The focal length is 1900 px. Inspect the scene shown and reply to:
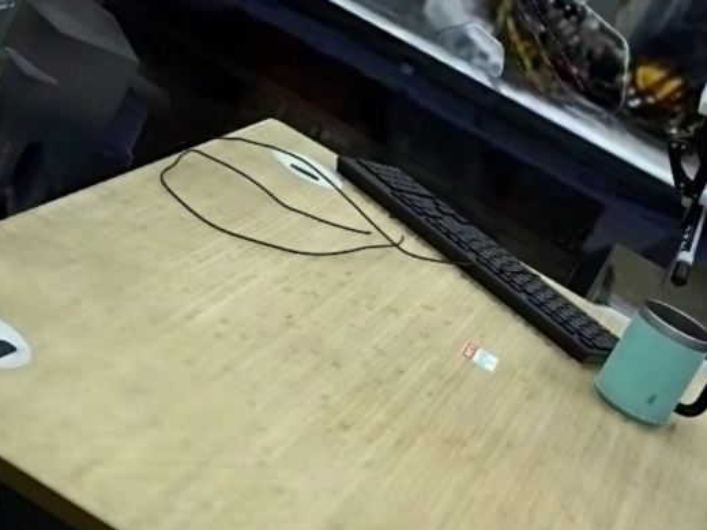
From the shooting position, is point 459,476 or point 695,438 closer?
point 459,476

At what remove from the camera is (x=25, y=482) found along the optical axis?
1.299 metres

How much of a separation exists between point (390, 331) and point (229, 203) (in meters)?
0.251

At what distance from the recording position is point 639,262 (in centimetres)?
306.0

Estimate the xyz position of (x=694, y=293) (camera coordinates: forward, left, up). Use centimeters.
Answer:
(280.2, -50.1, -4.2)

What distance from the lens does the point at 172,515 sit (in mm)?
1342

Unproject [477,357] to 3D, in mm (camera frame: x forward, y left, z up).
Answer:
(2001, -130, -97)

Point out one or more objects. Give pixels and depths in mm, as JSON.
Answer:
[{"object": "teal cup", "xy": [664, 352], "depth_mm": 2036}, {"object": "marker", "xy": [685, 248], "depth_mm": 2109}, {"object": "black keyboard", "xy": [470, 248], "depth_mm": 2286}]

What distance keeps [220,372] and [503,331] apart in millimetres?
583

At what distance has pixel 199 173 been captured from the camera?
2.108 meters

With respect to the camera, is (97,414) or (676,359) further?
(676,359)

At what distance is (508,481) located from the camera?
1.722 m

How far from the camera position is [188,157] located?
214.4 cm

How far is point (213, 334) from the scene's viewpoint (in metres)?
1.692

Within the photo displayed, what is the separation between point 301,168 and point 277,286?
18.05 inches

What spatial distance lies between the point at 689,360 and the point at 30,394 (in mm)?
874

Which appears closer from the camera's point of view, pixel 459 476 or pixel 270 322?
pixel 459 476

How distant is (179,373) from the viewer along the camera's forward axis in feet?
5.167
